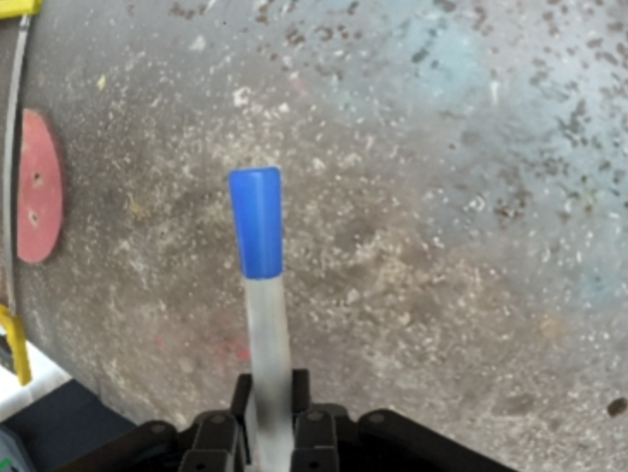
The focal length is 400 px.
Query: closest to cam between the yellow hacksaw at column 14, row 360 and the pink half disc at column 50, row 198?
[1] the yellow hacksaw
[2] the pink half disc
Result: 2
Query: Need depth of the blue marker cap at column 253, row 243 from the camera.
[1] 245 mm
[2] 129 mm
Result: 2
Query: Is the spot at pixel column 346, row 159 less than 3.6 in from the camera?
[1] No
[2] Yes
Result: 1
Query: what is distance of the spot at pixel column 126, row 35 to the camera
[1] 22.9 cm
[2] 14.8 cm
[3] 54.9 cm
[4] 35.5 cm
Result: 1
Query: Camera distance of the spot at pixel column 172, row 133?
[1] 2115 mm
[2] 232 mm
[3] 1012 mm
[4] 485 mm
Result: 2
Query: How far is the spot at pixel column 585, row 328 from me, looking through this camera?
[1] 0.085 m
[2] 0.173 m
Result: 2
